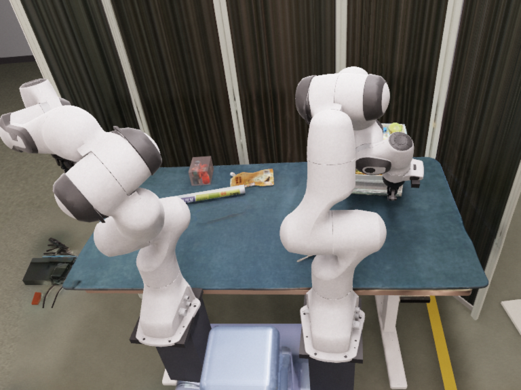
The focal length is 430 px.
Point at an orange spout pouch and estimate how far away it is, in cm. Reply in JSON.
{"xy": [264, 179], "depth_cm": 182.2}
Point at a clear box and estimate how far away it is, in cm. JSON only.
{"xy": [199, 172], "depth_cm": 182.2}
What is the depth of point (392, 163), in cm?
131.6
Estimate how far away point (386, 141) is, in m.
1.29
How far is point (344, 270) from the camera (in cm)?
106.7
